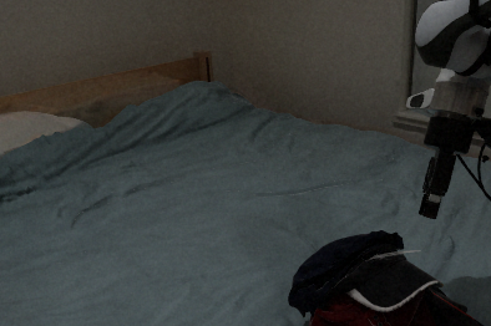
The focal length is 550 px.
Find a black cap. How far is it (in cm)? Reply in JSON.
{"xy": [363, 283], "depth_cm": 91.0}
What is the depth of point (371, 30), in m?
2.35
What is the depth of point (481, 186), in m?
1.01
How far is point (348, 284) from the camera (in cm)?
91.9
